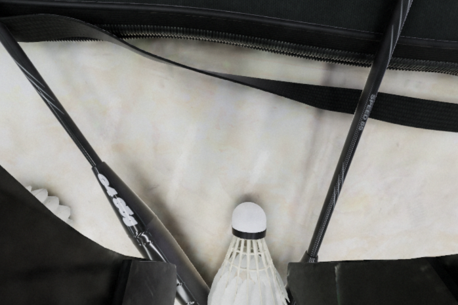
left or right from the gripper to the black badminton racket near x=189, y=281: left
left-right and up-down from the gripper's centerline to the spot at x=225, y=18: 0.1 inches to the left, then 4.7 inches up
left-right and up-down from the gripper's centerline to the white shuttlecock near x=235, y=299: 0.2 inches to the right, then 2.1 inches down
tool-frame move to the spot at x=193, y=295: 1.0 inches to the left, then 2.6 inches down, then 1.5 inches forward
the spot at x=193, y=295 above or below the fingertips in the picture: below
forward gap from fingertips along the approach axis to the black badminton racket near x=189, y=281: 1.6 inches
